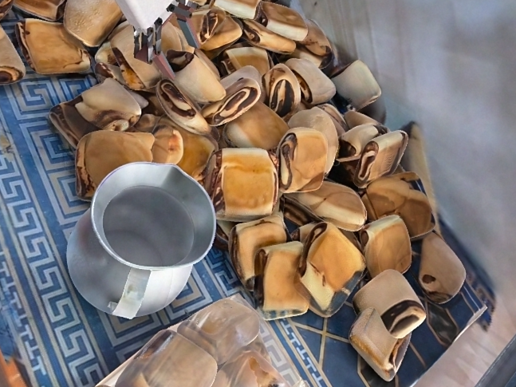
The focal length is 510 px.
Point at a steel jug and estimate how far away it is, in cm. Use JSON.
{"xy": [142, 252], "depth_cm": 76.0}
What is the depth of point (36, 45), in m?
0.837
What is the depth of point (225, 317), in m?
0.666
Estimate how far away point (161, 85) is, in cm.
84.1
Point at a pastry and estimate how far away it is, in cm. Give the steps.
Position in the image: (191, 76)
Opposite edges: (166, 51), (216, 101)
Apparent span = sqrt((216 - 166)^2 + (101 - 51)^2) = 71 px
Physical span ≈ 11.5 cm
Depth = focal length * physical span / apparent span = 510 * 11.5 / 71 = 82.6 cm
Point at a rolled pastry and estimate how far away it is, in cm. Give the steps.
Position in the image: (373, 158)
Opposite edges: (369, 183), (392, 131)
Apparent span = sqrt((392 - 369)^2 + (183 - 131)^2) = 57 px
Physical span ≈ 10.5 cm
Depth = focal length * physical span / apparent span = 510 * 10.5 / 57 = 93.9 cm
